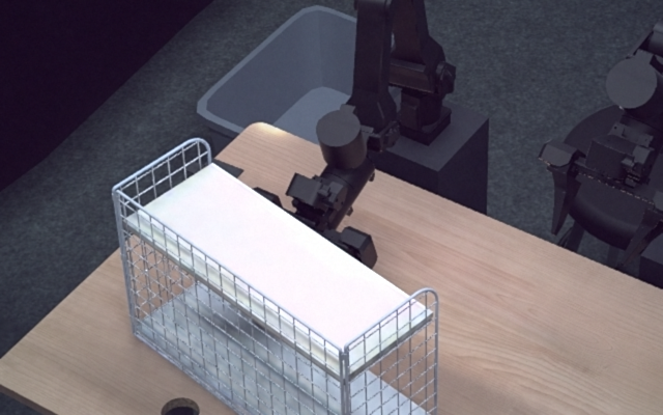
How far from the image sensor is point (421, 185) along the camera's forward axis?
2842 millimetres

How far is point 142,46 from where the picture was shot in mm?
3825

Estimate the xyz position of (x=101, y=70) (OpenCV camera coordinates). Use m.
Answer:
(-0.433, -0.258, 3.725)

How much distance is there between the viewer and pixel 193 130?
3914mm

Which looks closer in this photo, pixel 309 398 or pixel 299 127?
pixel 309 398

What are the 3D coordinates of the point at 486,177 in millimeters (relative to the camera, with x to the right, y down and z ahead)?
(231, -44, 2962)

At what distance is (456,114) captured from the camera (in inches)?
113.90

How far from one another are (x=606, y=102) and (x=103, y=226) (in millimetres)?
1027

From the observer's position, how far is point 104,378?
2531 mm

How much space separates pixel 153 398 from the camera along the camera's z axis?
2.502 metres

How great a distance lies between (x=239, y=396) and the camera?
2.450 m

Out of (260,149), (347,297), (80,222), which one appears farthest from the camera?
(80,222)

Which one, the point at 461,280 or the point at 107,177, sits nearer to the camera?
the point at 461,280

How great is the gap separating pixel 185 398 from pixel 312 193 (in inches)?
11.97

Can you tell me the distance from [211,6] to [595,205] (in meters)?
1.376

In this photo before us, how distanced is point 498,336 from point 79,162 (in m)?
1.497

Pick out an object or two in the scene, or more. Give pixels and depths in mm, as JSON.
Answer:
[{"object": "wire rack", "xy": [285, 311], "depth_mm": 2250}]

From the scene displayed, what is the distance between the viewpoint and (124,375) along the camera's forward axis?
253.4 cm
